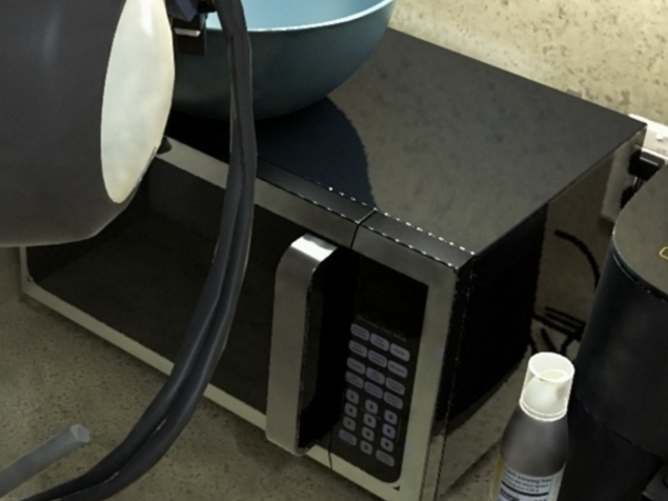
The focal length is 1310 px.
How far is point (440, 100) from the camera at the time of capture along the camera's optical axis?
1.18 metres

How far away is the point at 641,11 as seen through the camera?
1.17m

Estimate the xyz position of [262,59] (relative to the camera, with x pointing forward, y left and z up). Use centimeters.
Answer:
(100.5, 5.5, 14.7)

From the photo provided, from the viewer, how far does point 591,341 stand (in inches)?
40.01

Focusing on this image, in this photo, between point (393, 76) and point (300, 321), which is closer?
point (300, 321)

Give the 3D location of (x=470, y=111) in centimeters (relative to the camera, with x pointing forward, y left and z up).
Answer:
(116.7, -12.2, 12.4)

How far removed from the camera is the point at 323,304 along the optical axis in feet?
3.44

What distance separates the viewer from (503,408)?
1.17 m

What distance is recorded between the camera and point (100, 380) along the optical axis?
4.087ft

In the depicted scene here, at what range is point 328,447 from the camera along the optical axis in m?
1.12

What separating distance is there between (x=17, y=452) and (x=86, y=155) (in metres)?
0.86

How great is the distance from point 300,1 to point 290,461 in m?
0.43

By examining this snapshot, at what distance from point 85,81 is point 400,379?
2.334 feet

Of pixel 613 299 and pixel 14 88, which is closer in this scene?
pixel 14 88

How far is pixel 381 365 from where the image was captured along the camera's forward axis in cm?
103.9

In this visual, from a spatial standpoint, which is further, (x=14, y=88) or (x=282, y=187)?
(x=282, y=187)

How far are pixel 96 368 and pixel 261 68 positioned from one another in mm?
394
